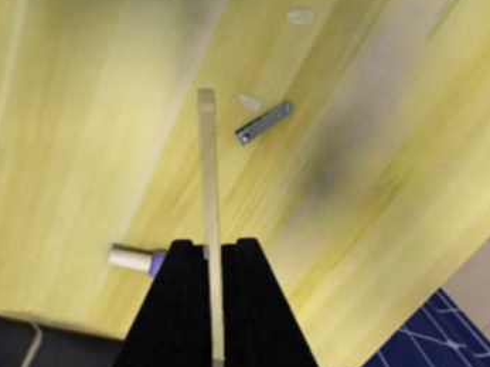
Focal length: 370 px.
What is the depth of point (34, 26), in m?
0.28
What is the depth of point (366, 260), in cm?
45.4
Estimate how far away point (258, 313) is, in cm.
4.6
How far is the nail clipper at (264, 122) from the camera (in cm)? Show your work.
Actual span: about 5.7 cm
Endpoints: (238, 138), (293, 105)
Apparent span = sqrt((293 - 238)^2 + (138 - 105)^2) = 64 px
Depth = focal length * actual span / apparent span = 370 * 5.7 / 64 = 33.0 cm
